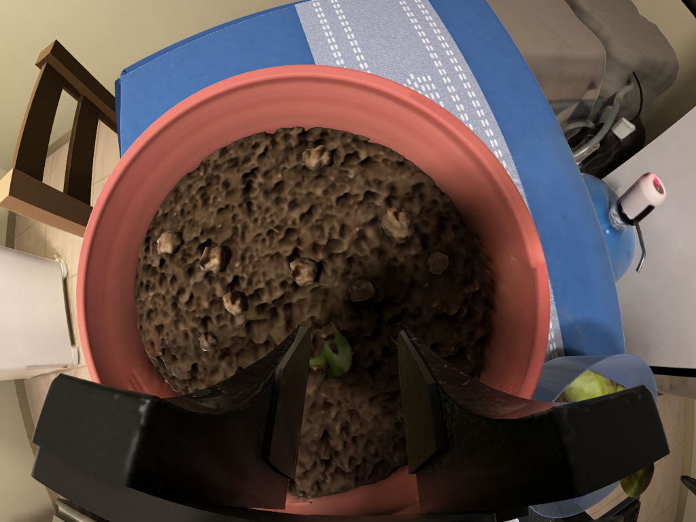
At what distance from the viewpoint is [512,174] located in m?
0.30

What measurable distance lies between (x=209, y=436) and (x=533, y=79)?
1.456 ft

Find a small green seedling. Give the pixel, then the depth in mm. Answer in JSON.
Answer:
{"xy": [344, 362], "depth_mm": 204}

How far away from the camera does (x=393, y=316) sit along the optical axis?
21.1 cm

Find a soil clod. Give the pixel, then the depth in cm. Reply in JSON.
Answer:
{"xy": [402, 229], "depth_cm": 20.4}

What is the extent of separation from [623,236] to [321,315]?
681 millimetres

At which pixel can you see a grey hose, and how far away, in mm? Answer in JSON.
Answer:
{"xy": [591, 145], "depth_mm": 501}

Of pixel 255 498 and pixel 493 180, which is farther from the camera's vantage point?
pixel 493 180

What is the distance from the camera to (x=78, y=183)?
0.51m

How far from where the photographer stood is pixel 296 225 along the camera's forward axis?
22.0 centimetres

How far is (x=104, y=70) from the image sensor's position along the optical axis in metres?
1.08

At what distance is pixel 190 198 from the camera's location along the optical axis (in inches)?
8.77

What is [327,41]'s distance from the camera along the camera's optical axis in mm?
313

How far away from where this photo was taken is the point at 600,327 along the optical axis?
285mm

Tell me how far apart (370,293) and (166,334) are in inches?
6.28

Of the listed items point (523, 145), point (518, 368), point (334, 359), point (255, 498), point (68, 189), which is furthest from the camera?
point (68, 189)

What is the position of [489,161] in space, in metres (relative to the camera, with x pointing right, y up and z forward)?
(0.082, 0.058, 0.169)

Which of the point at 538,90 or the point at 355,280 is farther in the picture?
the point at 538,90

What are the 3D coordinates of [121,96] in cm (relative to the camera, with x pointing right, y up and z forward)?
(-31.0, 22.6, 32.0)

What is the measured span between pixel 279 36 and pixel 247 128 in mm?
199

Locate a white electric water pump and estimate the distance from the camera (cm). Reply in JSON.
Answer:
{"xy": [632, 206], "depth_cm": 42.5}
